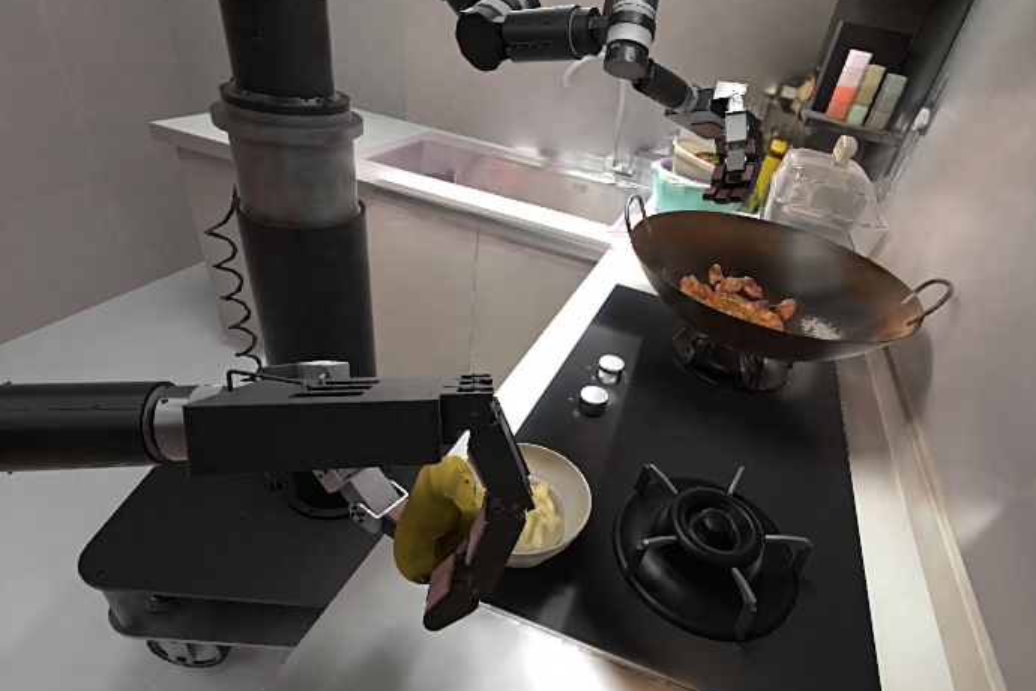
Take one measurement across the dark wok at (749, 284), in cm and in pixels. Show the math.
Real size: about 43.1 cm
Opposite edges: (633, 251), (914, 331)
Size in the image = sqrt((914 - 633)^2 + (331 - 251)^2) = 292 px
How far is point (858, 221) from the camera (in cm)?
105.4
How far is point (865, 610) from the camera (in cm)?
57.8
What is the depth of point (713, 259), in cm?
102.3
